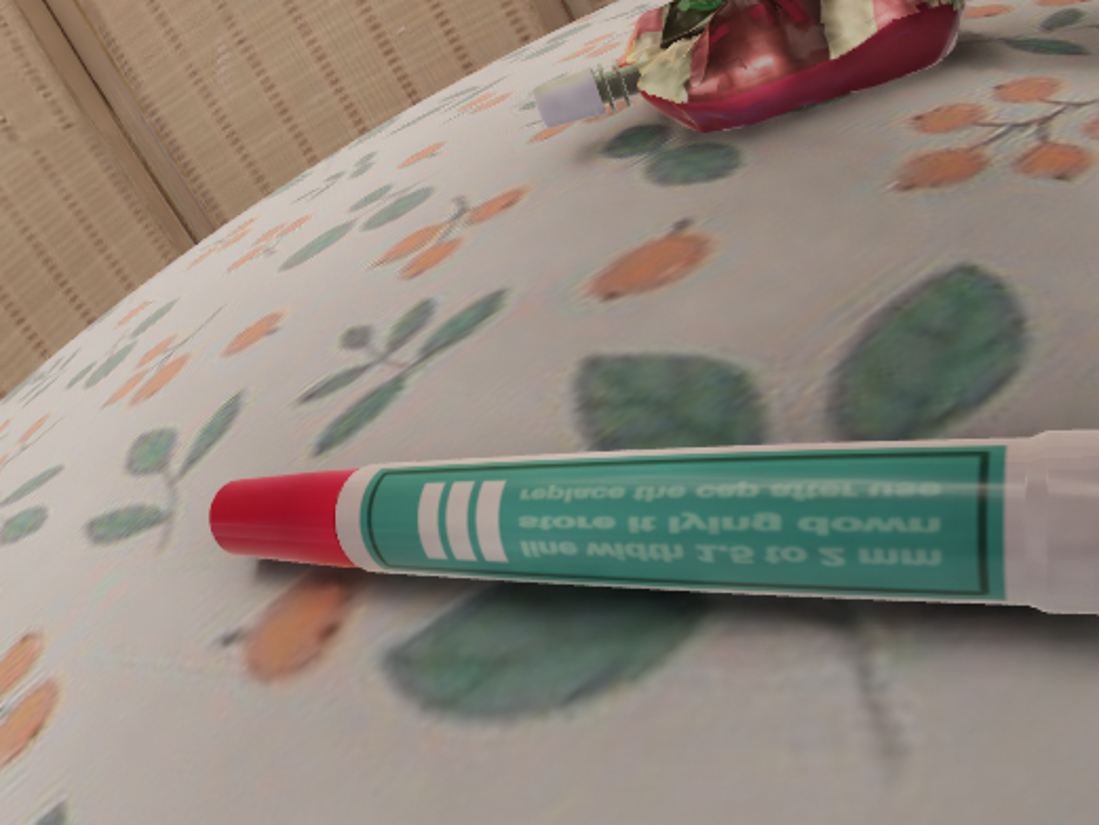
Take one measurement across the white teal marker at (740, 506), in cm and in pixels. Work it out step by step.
Real span: about 1.6 cm
Edges: (740, 445), (740, 592)
Span in the image = 592 - 445 = 147 px
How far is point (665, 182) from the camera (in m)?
0.20
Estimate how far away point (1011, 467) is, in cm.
6.8
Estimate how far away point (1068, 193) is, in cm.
12.4
